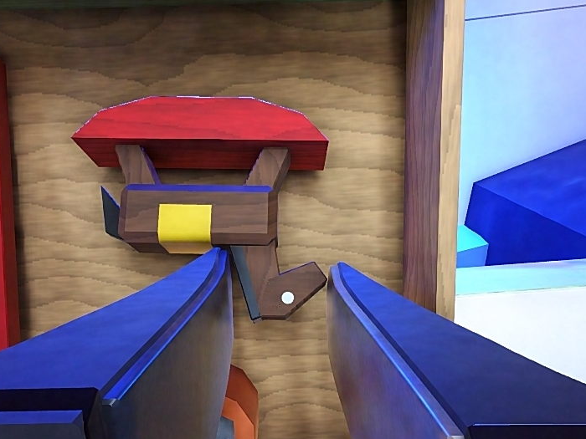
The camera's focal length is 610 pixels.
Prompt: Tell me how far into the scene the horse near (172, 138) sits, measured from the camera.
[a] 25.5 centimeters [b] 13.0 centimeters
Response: b

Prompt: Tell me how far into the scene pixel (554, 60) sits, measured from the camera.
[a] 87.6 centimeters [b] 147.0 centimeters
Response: a

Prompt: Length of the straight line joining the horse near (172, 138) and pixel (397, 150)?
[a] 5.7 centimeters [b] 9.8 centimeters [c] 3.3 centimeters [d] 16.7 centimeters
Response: a

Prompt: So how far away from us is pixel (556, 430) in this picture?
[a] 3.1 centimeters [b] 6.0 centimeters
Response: b

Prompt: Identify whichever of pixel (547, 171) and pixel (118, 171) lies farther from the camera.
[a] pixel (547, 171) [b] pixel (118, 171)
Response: a

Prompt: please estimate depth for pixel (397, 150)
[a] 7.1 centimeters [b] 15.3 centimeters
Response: b

